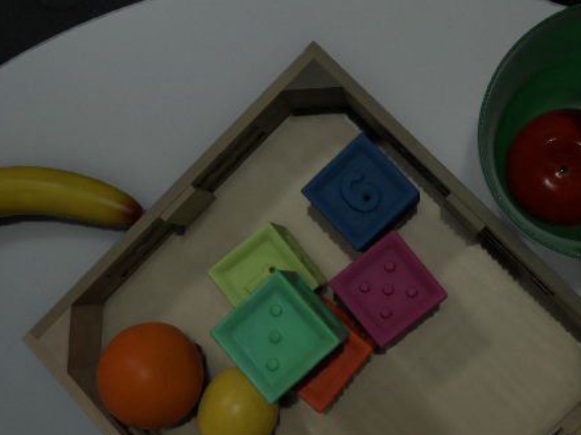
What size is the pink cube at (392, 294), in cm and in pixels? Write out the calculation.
Real span ≈ 5.4 cm
Edges: (360, 255), (415, 322)
Apparent span = sqrt((415 - 360)^2 + (322 - 255)^2) = 87 px
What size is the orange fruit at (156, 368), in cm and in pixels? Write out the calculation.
Real span ≈ 6.8 cm
Edges: (112, 413), (188, 337)
Apparent span = sqrt((188 - 112)^2 + (413 - 337)^2) = 107 px
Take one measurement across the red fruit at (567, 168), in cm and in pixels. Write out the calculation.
Real span ≈ 7.1 cm
Edges: (567, 108), (567, 227)
Apparent span = 227 - 108 = 119 px
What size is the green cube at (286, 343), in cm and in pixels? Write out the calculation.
Real span ≈ 5.3 cm
Edges: (246, 298), (311, 370)
Apparent span = sqrt((311 - 246)^2 + (370 - 298)^2) = 97 px
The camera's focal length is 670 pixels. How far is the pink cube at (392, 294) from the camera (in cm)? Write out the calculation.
Depth = focal length * real span / apparent span = 670 * 5.4 / 87 = 41.6 cm
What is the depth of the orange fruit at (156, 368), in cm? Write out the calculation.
Depth = focal length * real span / apparent span = 670 * 6.8 / 107 = 42.6 cm
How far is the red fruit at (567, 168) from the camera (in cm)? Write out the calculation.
Depth = focal length * real span / apparent span = 670 * 7.1 / 119 = 40.0 cm
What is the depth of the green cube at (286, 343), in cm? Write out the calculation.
Depth = focal length * real span / apparent span = 670 * 5.3 / 97 = 36.6 cm
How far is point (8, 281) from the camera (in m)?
0.512
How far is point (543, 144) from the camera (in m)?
0.391
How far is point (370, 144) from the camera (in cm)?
42.1
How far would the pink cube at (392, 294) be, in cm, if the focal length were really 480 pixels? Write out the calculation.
Depth = focal length * real span / apparent span = 480 * 5.4 / 87 = 29.8 cm
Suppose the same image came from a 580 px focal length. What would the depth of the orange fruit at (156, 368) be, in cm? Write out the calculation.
Depth = focal length * real span / apparent span = 580 * 6.8 / 107 = 36.9 cm
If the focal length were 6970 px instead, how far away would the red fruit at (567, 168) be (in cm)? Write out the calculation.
Depth = focal length * real span / apparent span = 6970 * 7.1 / 119 = 415.9 cm
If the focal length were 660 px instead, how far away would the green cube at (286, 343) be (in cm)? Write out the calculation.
Depth = focal length * real span / apparent span = 660 * 5.3 / 97 = 36.1 cm
